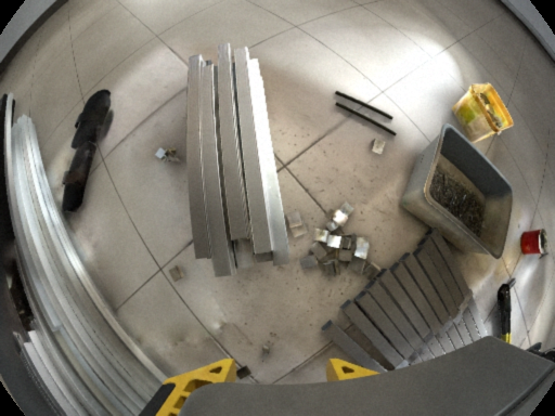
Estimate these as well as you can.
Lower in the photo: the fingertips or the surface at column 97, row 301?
The fingertips are lower in the photo.
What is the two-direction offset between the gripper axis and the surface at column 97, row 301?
To line the gripper up with the surface at column 97, row 301 in its own frame, it should move 36.6 cm left and 17.8 cm down.
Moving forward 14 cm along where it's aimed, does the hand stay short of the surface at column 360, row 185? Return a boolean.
True
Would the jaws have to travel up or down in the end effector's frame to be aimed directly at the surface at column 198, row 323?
To aim directly at the surface at column 198, row 323, the end effector must shift, in its own frame, down.
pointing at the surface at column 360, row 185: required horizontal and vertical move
Move 15.2 cm right and 1.5 cm up to align with the surface at column 360, row 185.
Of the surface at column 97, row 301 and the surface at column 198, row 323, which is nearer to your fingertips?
The surface at column 198, row 323 is the nearer one.
